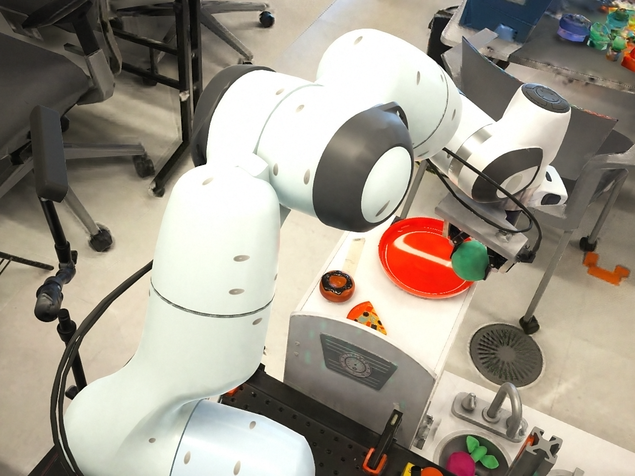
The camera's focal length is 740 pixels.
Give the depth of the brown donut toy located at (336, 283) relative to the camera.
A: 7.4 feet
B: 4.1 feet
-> B
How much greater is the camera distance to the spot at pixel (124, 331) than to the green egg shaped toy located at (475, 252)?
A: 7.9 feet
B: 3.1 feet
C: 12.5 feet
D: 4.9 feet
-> B
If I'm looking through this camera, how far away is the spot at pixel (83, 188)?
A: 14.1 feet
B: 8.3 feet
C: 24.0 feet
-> B
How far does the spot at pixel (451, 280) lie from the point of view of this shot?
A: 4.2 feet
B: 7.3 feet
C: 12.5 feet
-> A
